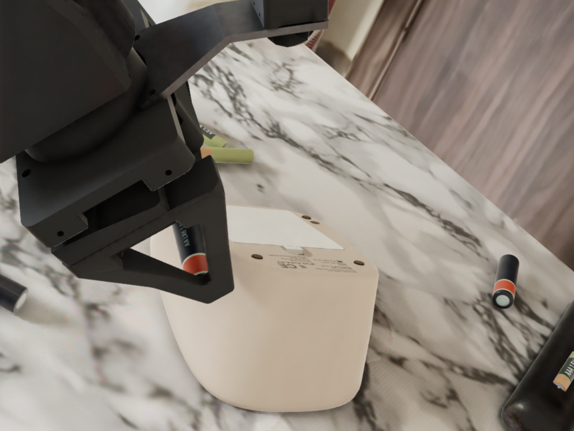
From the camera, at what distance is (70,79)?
0.31 metres

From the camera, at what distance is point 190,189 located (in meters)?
0.35

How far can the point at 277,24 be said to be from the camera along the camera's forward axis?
343mm

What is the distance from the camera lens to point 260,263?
44.3cm

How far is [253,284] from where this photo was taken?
1.445 ft

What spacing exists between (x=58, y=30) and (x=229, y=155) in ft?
1.08

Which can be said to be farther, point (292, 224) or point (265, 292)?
point (292, 224)

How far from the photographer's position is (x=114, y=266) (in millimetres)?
355

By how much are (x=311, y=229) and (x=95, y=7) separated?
242 mm

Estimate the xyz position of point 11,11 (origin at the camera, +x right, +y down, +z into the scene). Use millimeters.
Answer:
(-85, -63, 285)

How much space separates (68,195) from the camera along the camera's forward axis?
0.33m

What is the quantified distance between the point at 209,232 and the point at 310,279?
0.09m

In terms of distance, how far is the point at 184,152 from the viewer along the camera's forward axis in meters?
0.32

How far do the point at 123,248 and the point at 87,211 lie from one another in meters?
0.02

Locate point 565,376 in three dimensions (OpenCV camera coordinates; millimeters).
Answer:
(166, 96, 551)

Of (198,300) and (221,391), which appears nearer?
(198,300)

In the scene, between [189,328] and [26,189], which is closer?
[26,189]
